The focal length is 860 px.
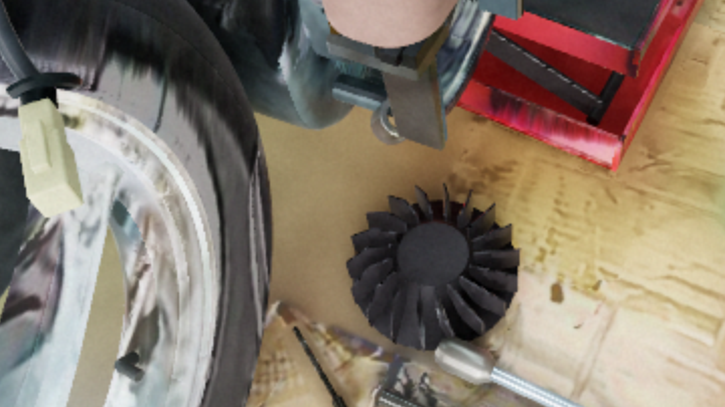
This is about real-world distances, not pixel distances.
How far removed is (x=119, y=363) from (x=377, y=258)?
0.21 m

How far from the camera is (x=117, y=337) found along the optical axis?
660mm

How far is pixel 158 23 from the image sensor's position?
358 mm

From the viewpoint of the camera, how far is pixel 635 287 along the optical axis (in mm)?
620

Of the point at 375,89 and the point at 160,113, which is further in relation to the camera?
the point at 375,89

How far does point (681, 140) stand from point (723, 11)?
0.16 meters

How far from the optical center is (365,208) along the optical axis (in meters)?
0.69

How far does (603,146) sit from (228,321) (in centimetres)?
32.2

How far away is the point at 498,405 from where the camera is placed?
0.59 m

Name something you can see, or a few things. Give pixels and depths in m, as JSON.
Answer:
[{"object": "cooling fan", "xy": [429, 260], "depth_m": 0.619}, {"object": "black cable", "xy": [63, 192], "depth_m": 0.254}]

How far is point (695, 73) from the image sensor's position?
714 mm

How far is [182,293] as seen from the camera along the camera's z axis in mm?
490

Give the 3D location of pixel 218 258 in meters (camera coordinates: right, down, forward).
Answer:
(-0.078, 0.030, 0.486)

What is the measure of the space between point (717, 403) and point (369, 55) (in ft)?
1.32

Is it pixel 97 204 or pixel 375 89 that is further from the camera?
pixel 375 89

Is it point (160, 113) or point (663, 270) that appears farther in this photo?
point (663, 270)

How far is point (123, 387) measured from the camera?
0.51 metres

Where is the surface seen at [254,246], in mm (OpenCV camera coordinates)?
(-60, 24, 503)
